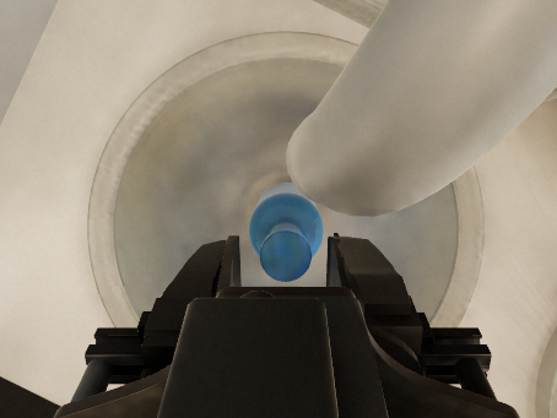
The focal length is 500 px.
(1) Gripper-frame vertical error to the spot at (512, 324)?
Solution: 5 centimeters down
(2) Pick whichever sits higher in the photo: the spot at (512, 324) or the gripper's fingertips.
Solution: the gripper's fingertips
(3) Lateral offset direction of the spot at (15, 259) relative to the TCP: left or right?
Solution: left
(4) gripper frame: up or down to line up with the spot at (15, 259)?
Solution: down
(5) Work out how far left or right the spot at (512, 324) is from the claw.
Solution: 10 centimeters right
